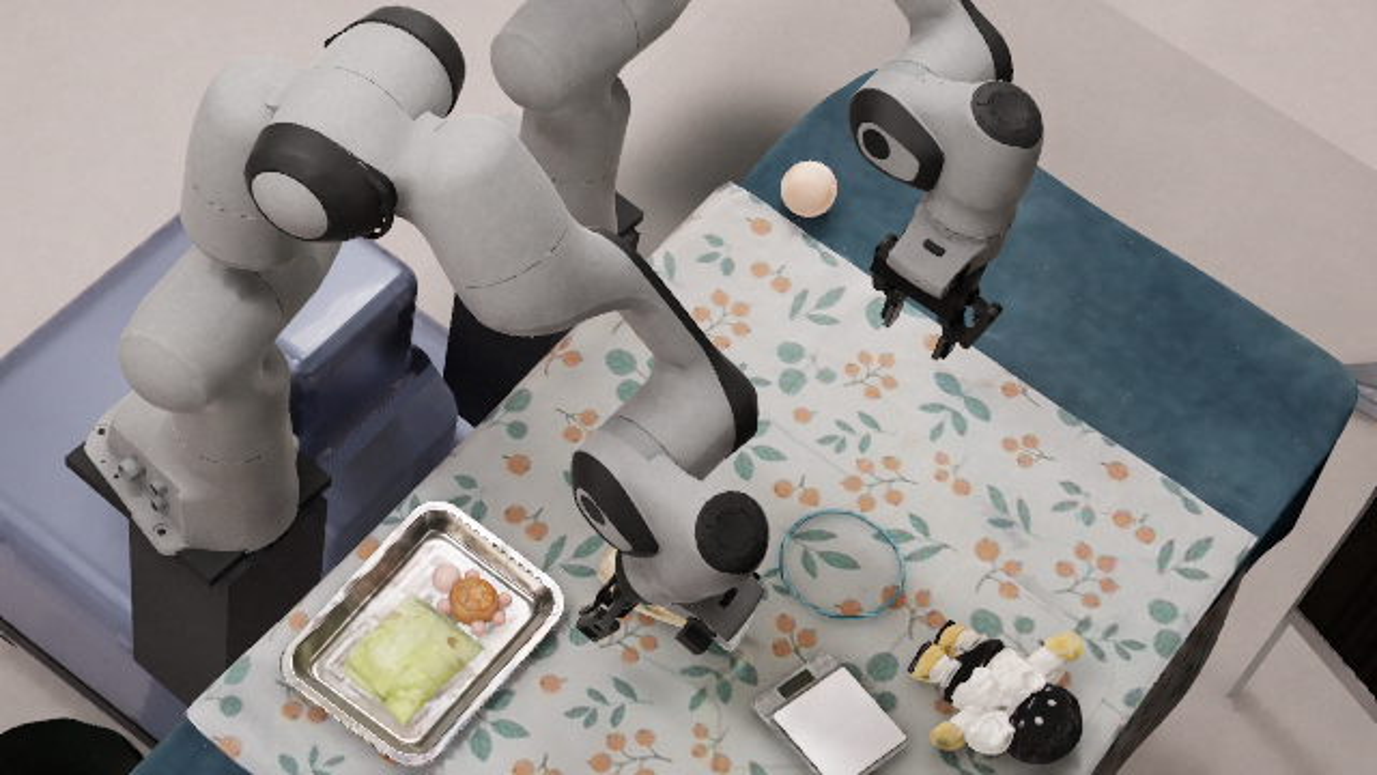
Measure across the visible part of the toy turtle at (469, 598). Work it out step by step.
Actual size ≈ 8.6 cm
Edges: (432, 574), (505, 623)
Size in pixels = √((505 - 432)² + (623 - 574)²) = 88 px
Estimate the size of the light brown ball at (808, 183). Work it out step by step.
Actual size ≈ 6.2 cm
Edges: (808, 161), (808, 217)
Size in pixels = 217 - 161 = 56 px
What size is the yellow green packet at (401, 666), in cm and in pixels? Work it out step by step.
Actual size ≈ 11.0 cm
Edges: (373, 695), (449, 619)
Size in pixels = √((449 - 373)² + (695 - 619)²) = 107 px
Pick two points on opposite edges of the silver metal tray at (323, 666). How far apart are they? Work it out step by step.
Actual size ≈ 18.7 cm
Edges: (355, 572), (492, 695)
Size in pixels = √((492 - 355)² + (695 - 572)²) = 184 px
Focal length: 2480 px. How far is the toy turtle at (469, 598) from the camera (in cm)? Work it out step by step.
Depth = focal length × actual size / size in pixels = 2480 × 8.6 / 88 = 242.4 cm
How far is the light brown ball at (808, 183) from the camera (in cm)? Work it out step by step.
Depth = focal length × actual size / size in pixels = 2480 × 6.2 / 56 = 274.6 cm
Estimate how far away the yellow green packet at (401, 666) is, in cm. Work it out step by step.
Depth = focal length × actual size / size in pixels = 2480 × 11.0 / 107 = 255.0 cm
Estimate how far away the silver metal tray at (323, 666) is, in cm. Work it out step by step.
Depth = focal length × actual size / size in pixels = 2480 × 18.7 / 184 = 252.0 cm
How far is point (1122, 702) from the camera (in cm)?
252.3
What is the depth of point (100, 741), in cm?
284.5
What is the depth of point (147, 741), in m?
2.918
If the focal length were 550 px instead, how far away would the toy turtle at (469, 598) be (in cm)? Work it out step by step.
Depth = focal length × actual size / size in pixels = 550 × 8.6 / 88 = 53.8 cm
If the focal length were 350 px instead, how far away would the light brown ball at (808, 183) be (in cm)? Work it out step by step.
Depth = focal length × actual size / size in pixels = 350 × 6.2 / 56 = 38.8 cm
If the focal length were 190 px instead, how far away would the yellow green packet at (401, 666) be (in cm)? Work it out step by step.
Depth = focal length × actual size / size in pixels = 190 × 11.0 / 107 = 19.5 cm
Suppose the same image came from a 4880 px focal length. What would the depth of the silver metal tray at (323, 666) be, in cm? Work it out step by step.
Depth = focal length × actual size / size in pixels = 4880 × 18.7 / 184 = 496.0 cm
